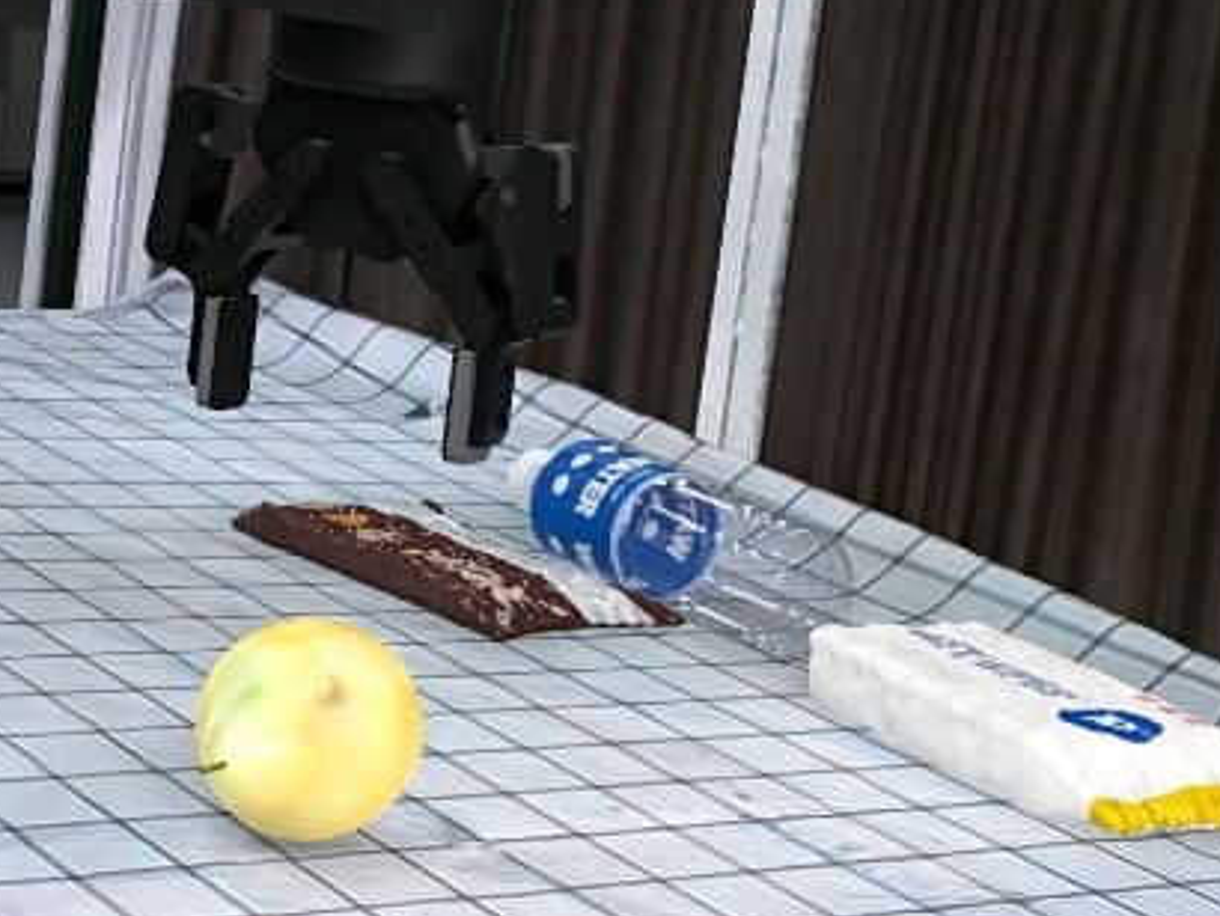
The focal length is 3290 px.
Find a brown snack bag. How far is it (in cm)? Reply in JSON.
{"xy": [424, 575], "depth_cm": 141.9}
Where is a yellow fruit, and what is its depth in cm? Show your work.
Location: (352, 733)
Endpoints: (196, 730), (421, 730)
Apparent span = 421 - 196 = 225 px
Real span: about 7.3 cm
Depth = focal length * real span / apparent span = 3290 * 7.3 / 225 = 106.7 cm
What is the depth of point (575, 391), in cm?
181.2
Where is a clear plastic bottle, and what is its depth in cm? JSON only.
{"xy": [602, 501], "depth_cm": 149.4}
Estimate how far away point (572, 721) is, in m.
1.280
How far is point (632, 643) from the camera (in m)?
1.416
